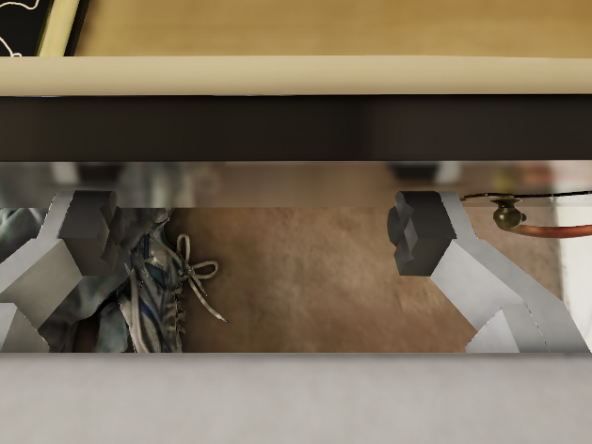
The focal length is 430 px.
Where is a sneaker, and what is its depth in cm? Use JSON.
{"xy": [154, 262], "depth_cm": 61.4}
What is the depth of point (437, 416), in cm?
6.8
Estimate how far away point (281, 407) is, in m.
0.069
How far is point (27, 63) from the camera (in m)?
0.084
